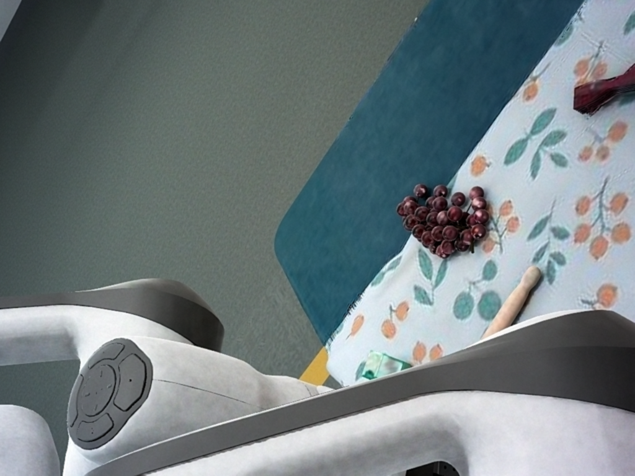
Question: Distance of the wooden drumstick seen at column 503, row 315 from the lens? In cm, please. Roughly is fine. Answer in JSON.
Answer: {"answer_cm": 102}

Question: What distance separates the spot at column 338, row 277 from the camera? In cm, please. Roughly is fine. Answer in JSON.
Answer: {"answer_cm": 131}

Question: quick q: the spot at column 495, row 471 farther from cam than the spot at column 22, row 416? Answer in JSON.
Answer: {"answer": false}

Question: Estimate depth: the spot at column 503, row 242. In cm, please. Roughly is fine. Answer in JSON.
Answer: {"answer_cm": 108}

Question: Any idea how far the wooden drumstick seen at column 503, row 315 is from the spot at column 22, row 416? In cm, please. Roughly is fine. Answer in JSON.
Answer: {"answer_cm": 49}

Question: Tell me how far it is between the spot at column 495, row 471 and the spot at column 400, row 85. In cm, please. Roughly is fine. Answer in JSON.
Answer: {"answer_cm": 98}

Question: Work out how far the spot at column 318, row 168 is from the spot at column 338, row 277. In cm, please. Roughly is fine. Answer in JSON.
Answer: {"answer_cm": 20}

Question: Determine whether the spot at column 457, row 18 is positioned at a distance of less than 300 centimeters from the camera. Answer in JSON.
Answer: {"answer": true}

